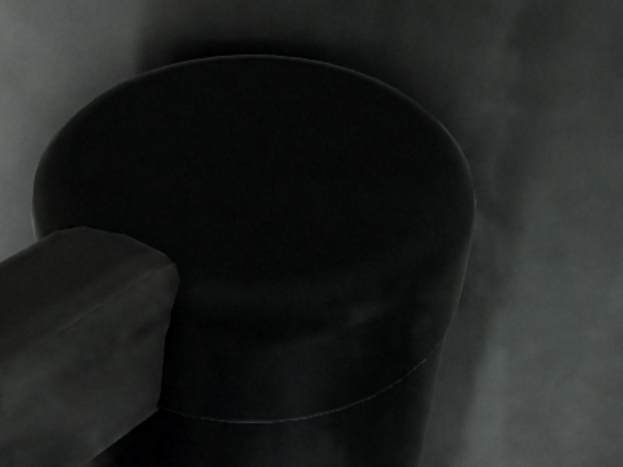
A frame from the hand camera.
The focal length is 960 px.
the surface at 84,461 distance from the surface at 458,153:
4 centimetres.
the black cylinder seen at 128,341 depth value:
7 centimetres.
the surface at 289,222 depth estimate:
8 centimetres.
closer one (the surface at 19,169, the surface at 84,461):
The surface at 84,461.
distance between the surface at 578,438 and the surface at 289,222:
9 centimetres.
